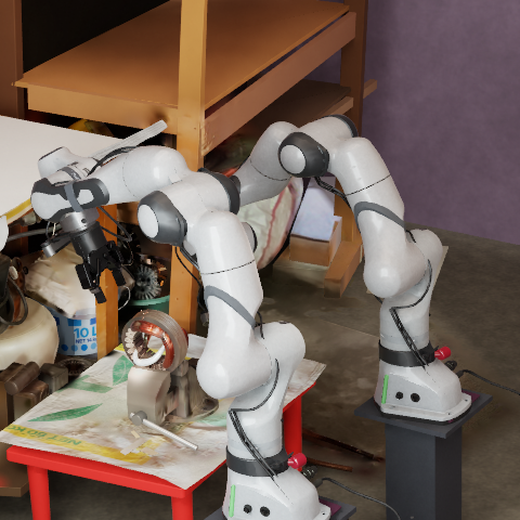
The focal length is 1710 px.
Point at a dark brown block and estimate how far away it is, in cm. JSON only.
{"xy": [17, 399], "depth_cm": 410.1}
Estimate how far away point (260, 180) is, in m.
3.954
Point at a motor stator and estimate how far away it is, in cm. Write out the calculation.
Pixel: (137, 350)
Edge pixels: (122, 333), (188, 346)
Apparent span = √((188 - 122)² + (346 - 333)²) = 67 px
True span ≈ 15.4 cm
Depth = focal length × true span / apparent span = 1710 × 15.4 / 67 = 393.0 cm
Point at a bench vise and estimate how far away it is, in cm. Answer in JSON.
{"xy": [178, 397], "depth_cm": 393.6}
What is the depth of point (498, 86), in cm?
568.7
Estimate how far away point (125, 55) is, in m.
4.844
